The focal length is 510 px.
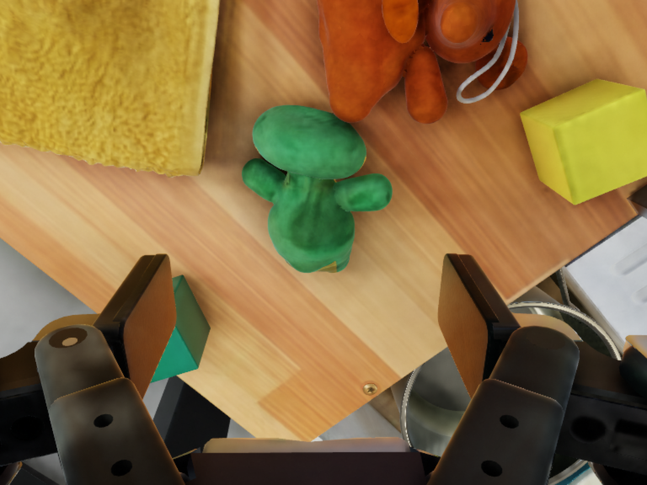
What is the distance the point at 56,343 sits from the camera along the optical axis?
91mm

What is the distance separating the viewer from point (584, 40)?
0.606 ft

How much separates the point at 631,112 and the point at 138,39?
15.9 centimetres

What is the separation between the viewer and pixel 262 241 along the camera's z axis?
0.697 feet

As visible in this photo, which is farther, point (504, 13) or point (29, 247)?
point (29, 247)

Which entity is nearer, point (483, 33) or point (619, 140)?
point (483, 33)

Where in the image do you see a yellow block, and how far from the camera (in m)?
(601, 135), 0.168 m

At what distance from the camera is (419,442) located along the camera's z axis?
1.058ft

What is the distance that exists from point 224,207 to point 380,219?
63 mm

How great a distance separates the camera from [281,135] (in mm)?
170

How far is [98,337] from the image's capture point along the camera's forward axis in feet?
0.305

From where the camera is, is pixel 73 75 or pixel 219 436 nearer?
pixel 73 75

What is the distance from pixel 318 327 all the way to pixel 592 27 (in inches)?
6.16

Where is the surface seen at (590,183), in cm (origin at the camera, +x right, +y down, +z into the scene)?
(8.9, -2.0, 17.5)

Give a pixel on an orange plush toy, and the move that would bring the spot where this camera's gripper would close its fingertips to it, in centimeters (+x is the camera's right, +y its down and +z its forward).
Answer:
[375,47], offset (2.1, -6.9, 0.8)

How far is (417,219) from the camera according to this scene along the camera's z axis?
210mm

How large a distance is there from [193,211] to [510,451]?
0.542 feet

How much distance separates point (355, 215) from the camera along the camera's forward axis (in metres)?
0.209

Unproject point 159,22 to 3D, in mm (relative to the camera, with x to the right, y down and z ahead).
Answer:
(-53, -71, 164)

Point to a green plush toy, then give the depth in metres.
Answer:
(285, 138), 0.169 metres
